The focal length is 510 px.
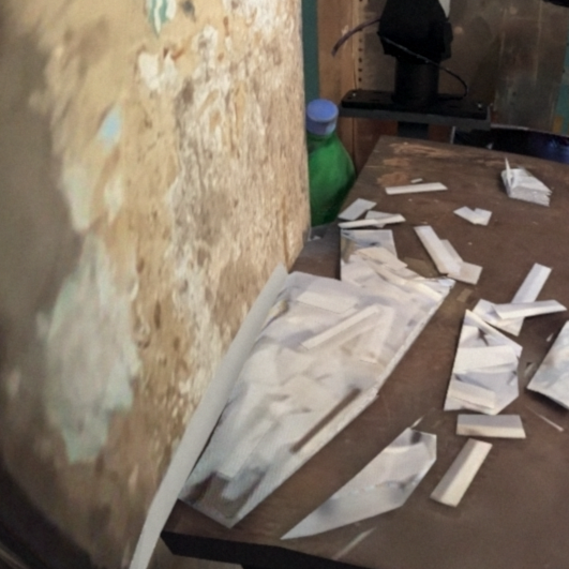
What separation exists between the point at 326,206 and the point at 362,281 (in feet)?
0.57

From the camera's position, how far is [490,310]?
0.32 m

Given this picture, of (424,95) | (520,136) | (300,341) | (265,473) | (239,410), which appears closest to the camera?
(265,473)

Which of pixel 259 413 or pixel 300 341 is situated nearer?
pixel 259 413

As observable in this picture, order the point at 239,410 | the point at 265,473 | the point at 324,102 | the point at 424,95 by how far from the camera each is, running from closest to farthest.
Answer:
the point at 265,473
the point at 239,410
the point at 324,102
the point at 424,95

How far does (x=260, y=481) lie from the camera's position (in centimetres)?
23.4

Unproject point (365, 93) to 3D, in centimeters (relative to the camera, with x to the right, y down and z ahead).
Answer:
(10.9, -27.7, 69.8)

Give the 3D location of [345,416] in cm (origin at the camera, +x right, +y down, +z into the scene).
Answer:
(3.1, 6.8, 25.5)

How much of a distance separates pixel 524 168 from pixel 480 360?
12.62 inches

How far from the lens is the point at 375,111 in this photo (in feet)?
2.16

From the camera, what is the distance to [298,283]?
1.114ft

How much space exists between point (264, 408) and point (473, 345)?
0.13 meters

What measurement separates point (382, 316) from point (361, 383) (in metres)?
0.05

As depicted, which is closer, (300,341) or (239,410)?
(239,410)

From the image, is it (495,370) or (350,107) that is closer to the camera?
(495,370)

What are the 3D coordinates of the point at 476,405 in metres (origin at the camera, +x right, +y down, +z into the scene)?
(0.104, 0.065, 0.259)

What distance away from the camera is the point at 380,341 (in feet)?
0.95

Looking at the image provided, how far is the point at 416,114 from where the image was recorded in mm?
643

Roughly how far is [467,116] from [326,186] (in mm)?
278

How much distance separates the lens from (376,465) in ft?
0.77

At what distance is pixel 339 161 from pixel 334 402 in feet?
0.92

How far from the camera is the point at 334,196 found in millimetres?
493

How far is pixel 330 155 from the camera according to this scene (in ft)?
1.52
